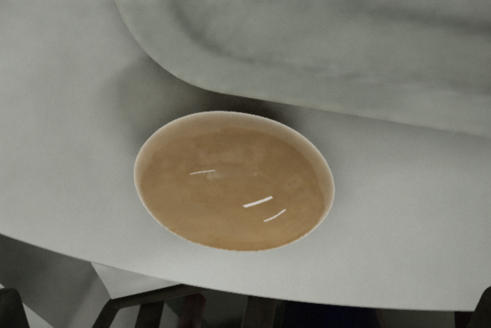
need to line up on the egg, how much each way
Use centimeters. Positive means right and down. 0.5, -0.9
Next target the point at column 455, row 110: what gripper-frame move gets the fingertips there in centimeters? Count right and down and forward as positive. 5.2, -2.8, 2.5
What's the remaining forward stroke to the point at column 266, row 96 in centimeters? 3.3
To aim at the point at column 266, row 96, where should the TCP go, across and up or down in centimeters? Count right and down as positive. 0.7, -2.9
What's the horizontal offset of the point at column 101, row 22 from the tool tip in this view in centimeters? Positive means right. -4.4
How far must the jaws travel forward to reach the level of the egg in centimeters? 2.5
